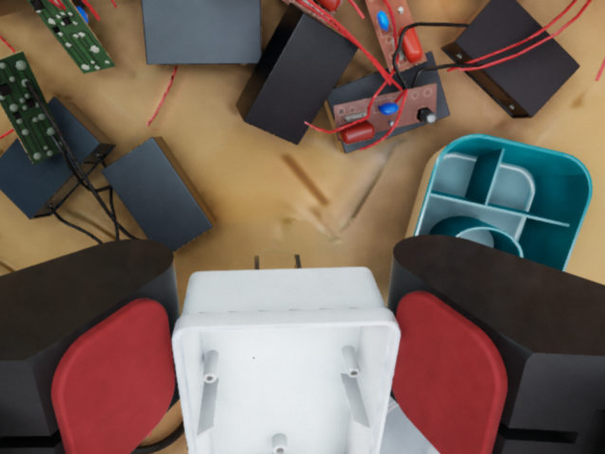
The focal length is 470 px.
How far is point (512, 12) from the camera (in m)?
0.20
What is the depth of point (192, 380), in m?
0.12
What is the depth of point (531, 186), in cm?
22.3
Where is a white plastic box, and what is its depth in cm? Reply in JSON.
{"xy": [307, 331], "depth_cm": 13.9}
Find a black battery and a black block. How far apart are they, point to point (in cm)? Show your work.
Black battery: at (293, 85), depth ≈ 19.0 cm
Black block: at (146, 167), depth ≈ 20.8 cm
Gap across the image ≈ 7.1 cm
Depth gap = 20.8 - 19.0 = 1.8 cm
Total distance = sqrt(gap across the image^2 + depth gap^2) = sqrt(7.1^2 + 1.8^2) = 7.3 cm
